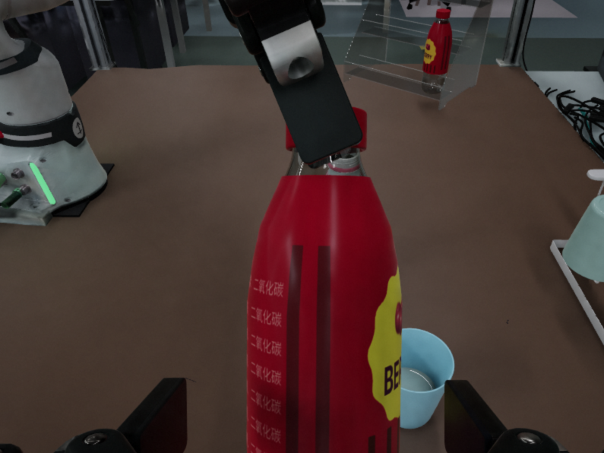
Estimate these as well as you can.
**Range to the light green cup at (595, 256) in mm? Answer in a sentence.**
It's 548 mm away.

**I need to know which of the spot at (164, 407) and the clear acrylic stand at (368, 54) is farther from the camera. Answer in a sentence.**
It's the clear acrylic stand at (368, 54).

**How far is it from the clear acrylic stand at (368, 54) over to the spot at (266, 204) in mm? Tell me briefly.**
Roughly 667 mm in a straight line.

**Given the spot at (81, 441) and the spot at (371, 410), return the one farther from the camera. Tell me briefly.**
The spot at (371, 410), I'd say.

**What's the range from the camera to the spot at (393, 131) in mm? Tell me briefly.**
Approximately 1028 mm.

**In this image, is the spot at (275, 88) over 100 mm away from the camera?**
Yes

